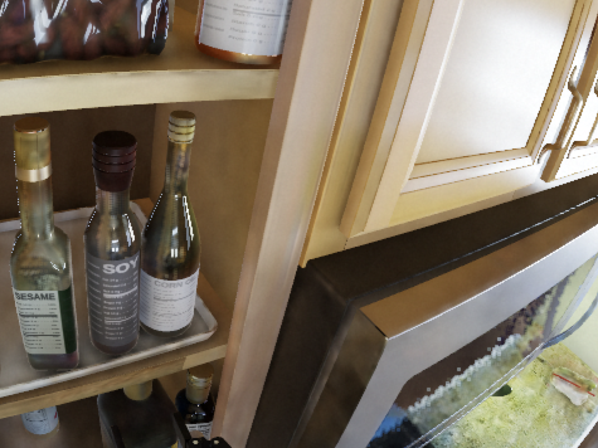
farther item, the spot at (x=256, y=139) vs the spot at (x=281, y=13) ... the spot at (x=256, y=139)
farther item, the microwave @ (x=393, y=349) vs the spot at (x=559, y=201) ... the spot at (x=559, y=201)
farther item, the dark bottle @ (x=121, y=262) vs the spot at (x=500, y=175) ... the spot at (x=500, y=175)
farther item, the spot at (x=511, y=79) vs the spot at (x=438, y=400) ... the spot at (x=438, y=400)
